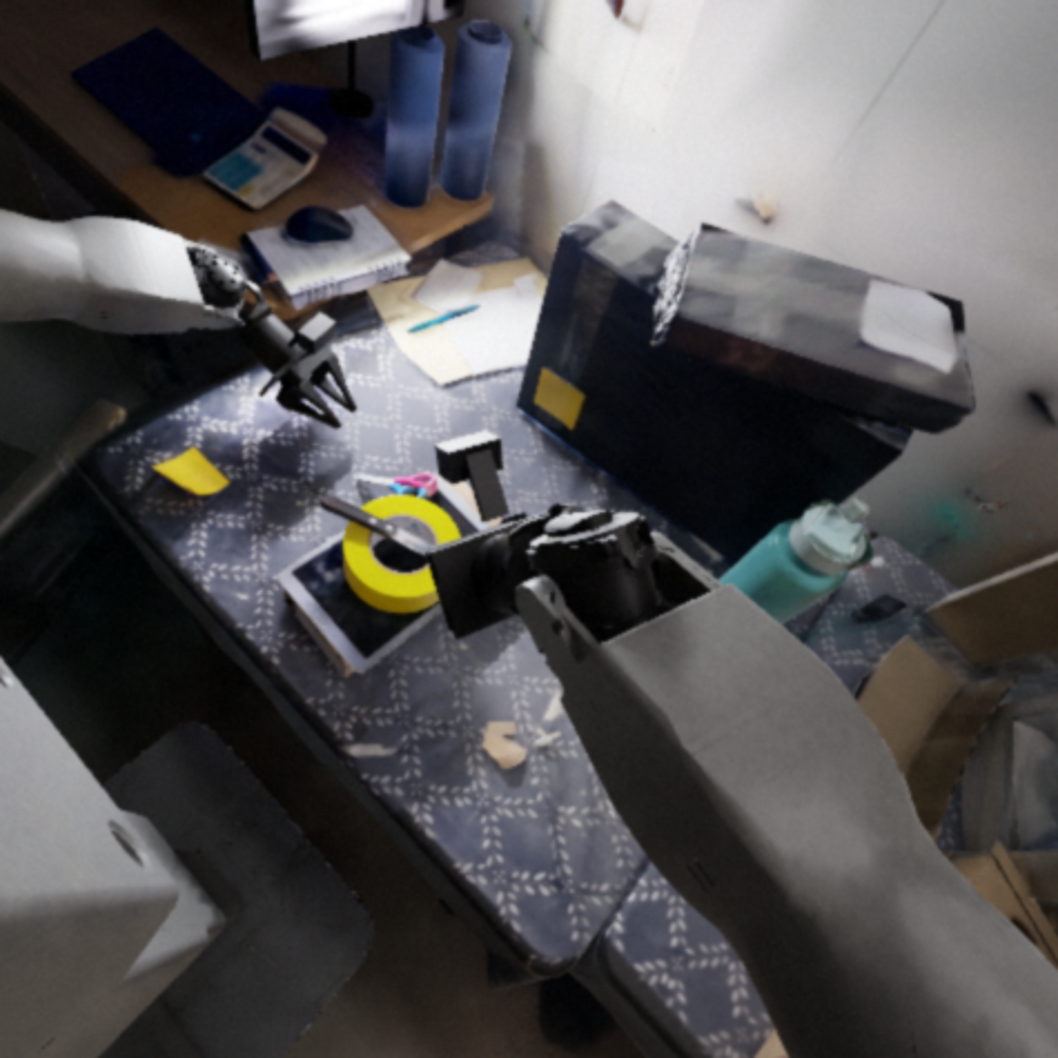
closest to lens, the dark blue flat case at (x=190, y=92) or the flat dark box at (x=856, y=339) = flat dark box
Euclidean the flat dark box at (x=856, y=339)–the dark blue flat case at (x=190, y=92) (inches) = 46
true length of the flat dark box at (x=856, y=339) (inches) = 12
